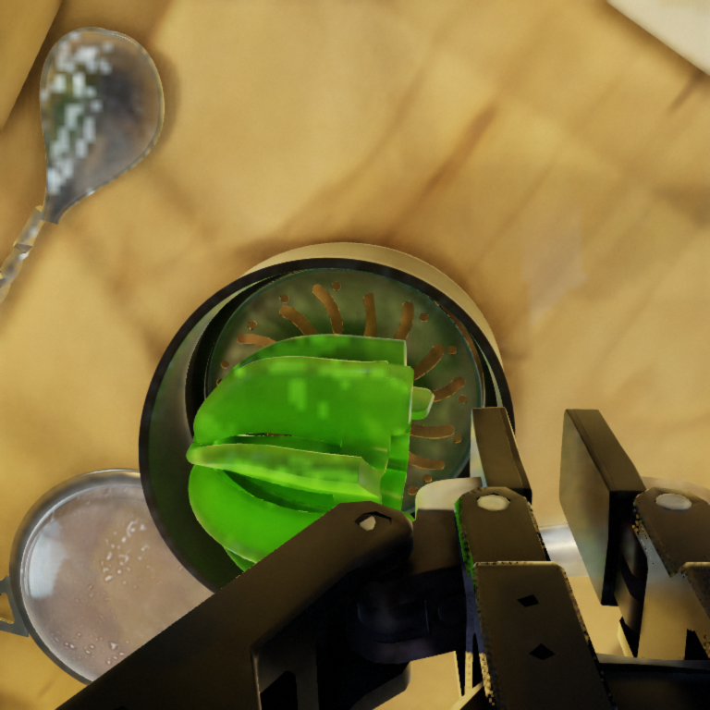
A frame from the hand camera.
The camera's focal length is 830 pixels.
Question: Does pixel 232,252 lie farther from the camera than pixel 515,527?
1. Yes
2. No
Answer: 1

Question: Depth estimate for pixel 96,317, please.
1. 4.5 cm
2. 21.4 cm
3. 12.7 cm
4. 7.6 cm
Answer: 2

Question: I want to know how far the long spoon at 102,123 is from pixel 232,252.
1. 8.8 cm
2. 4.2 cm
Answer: 2

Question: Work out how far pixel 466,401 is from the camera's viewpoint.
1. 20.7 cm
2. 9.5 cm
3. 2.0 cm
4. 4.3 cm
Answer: 1

